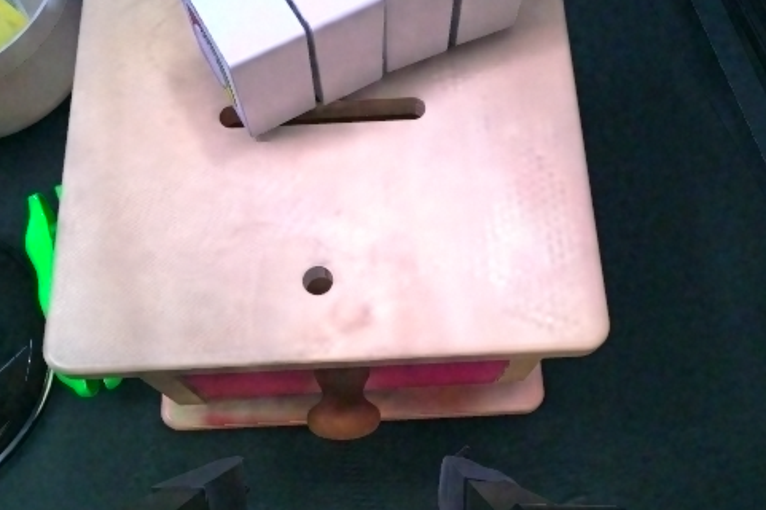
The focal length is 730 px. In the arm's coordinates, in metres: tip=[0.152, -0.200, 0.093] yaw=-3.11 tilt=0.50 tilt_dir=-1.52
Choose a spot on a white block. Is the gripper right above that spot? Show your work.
White block: pixel (230, 19)
Spot straight below the gripper: (360, 497)
Gap right in the image ≈ -0.028 m
Gap up in the image ≈ 0.106 m
Image right, in the arm's axes = (cos(yaw), sin(yaw)) = (cos(-3.11), sin(-3.11)) = (-1.000, -0.032)
Image up, in the arm's axes = (-sin(yaw), cos(yaw)) = (0.032, -1.000)
Move = gap right × image right + gap up × image up = -0.028 × (-1.000, -0.032) + 0.106 × (0.032, -1.000) = (0.031, -0.105) m
Target = tip + move = (0.152, -0.200) + (0.031, -0.105) = (0.183, -0.305) m
Length of the move = √(0.031² + (-0.105)²) = 0.109 m
Lined up (within 0.02 m)? 0.109 ≥ 0.02, so no
